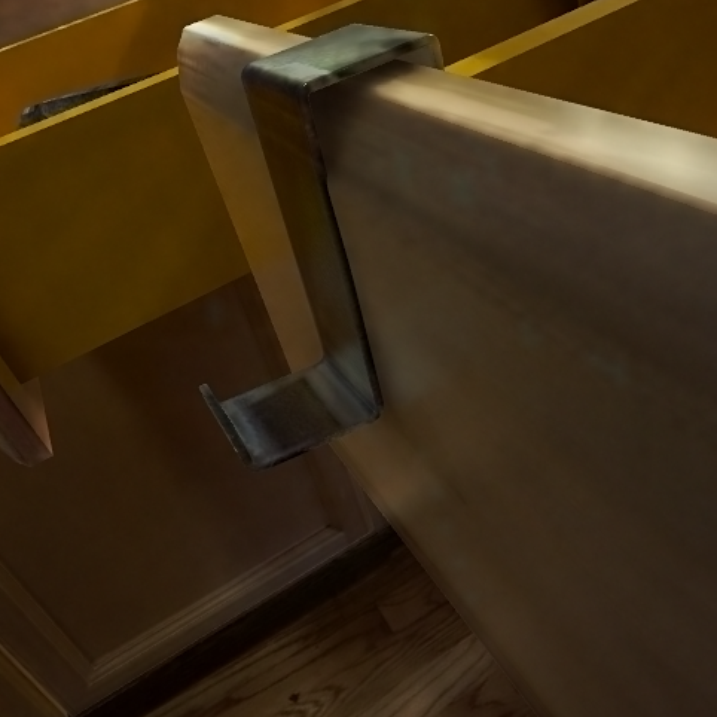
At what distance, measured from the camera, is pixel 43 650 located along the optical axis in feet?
2.438

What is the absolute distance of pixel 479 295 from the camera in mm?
77

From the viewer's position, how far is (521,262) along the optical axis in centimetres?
6.9

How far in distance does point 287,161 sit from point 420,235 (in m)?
0.038

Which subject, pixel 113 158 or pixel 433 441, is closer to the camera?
pixel 433 441

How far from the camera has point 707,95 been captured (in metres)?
0.217

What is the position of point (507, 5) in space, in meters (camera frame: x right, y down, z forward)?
(0.068, -0.162, 0.304)

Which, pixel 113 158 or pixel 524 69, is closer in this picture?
pixel 524 69

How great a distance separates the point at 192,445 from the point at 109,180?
1.633ft

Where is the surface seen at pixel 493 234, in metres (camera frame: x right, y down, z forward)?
(0.014, -0.013, 0.072)

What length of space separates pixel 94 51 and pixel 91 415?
0.340 m

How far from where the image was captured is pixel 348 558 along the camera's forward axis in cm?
105.8

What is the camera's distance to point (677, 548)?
0.067 meters

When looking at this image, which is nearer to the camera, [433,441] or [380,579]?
[433,441]

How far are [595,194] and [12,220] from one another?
0.240 m

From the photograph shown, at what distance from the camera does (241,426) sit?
138 millimetres

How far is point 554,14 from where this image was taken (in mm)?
319

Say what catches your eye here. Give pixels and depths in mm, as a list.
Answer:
- metal hook (296, 427): 135 mm
